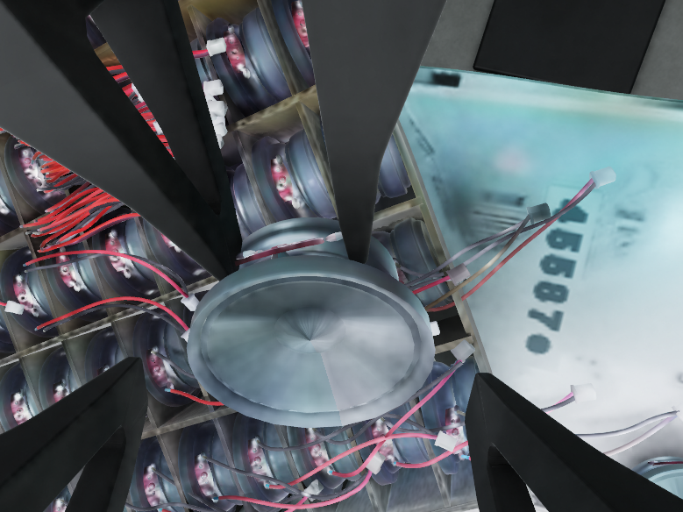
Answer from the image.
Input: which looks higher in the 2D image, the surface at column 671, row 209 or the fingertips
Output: The surface at column 671, row 209.
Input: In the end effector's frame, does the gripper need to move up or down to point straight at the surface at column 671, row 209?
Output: Down.
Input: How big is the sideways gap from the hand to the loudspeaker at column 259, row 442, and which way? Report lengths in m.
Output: 0.022 m to the left.
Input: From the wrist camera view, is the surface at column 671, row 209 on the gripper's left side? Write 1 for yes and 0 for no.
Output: 0
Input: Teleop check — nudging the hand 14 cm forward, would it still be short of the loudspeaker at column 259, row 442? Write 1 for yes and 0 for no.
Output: 0
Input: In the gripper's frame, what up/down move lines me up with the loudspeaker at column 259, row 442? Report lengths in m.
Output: 0.119 m down.
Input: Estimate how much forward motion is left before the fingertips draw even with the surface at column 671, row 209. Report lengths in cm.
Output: About 14.1 cm.
